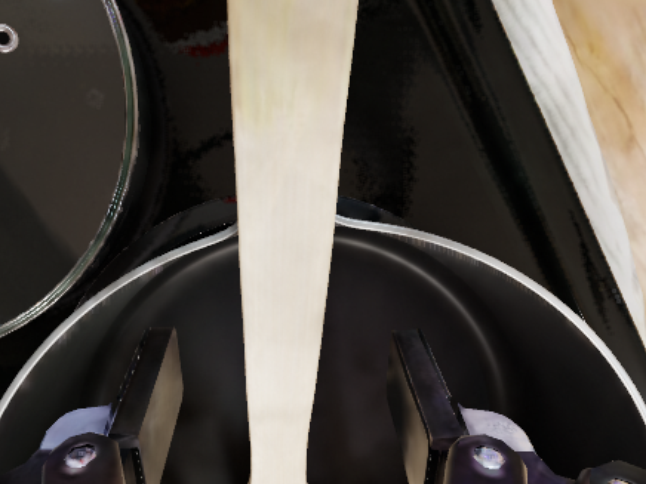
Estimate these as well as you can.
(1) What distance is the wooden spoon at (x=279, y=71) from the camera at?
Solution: Approximately 10.0 cm.
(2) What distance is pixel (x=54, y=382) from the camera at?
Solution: Approximately 15.8 cm.
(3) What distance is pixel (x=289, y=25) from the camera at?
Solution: Approximately 9.6 cm.
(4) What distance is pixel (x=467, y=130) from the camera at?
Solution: Approximately 24.1 cm.
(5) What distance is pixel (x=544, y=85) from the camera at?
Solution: Approximately 30.8 cm.
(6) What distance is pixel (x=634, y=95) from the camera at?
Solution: Approximately 120.5 cm.
